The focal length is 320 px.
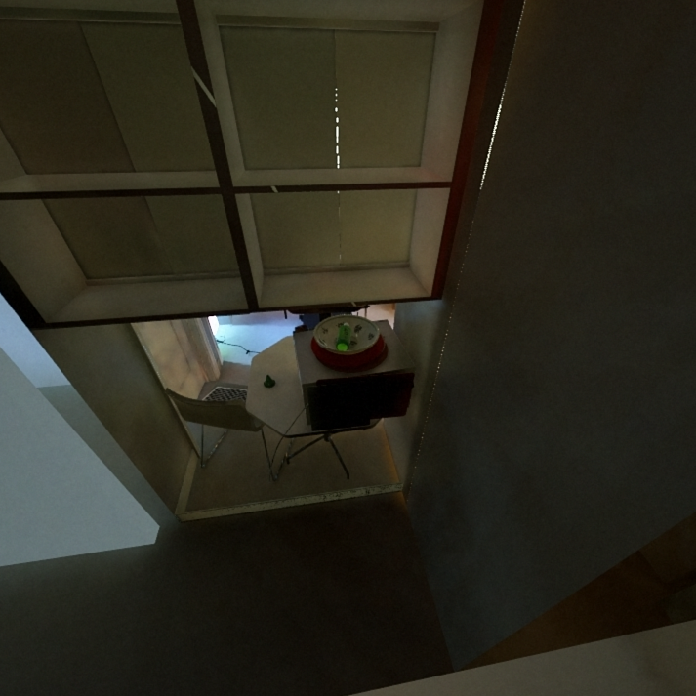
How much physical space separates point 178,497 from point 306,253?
66.42 inches

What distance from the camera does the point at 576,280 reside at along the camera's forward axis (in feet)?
2.003

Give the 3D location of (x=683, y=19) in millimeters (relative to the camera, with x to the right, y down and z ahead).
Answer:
(428, -410, 442)

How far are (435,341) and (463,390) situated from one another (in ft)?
0.937

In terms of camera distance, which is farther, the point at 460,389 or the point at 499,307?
the point at 460,389

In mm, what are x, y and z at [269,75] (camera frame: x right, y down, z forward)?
(-233, -808, 1069)

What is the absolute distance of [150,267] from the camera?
1.338m

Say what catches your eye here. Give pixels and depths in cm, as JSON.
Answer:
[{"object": "rectangular panel", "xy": [28, 100], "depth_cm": 103.6}, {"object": "chair", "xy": [213, 417], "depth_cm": 179.6}]

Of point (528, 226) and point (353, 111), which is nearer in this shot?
point (528, 226)

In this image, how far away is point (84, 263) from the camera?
1298 mm

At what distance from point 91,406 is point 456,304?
1491 millimetres

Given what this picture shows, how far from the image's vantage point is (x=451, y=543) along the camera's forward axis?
1.268 m

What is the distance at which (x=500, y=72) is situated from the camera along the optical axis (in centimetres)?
82.7

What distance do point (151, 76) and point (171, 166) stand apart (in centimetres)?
22.1

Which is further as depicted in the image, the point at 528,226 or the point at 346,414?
the point at 346,414

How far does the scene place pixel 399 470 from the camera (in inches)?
81.91

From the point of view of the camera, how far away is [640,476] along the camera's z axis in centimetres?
48.6

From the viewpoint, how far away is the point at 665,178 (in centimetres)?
46.0
